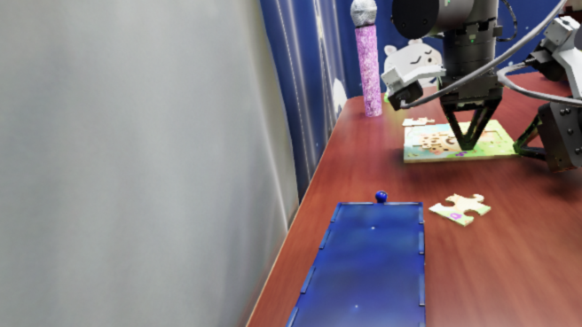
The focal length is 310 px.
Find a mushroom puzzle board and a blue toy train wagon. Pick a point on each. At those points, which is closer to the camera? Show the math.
Mushroom puzzle board: pixel (436, 153), depth: about 43.1 cm
Blue toy train wagon: pixel (371, 288), depth: about 18.2 cm
Comparison: 18.2 < 43.1
Answer: blue toy train wagon
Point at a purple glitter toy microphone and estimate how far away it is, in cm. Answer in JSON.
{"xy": [361, 10], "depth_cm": 56.8}
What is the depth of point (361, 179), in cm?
40.8
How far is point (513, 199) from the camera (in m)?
0.309
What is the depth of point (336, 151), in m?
0.514
